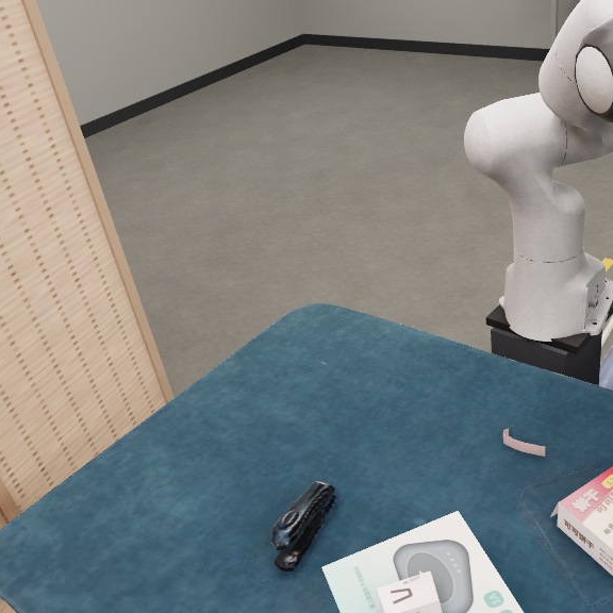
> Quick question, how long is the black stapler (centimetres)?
11.5cm
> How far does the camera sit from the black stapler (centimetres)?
89.4cm
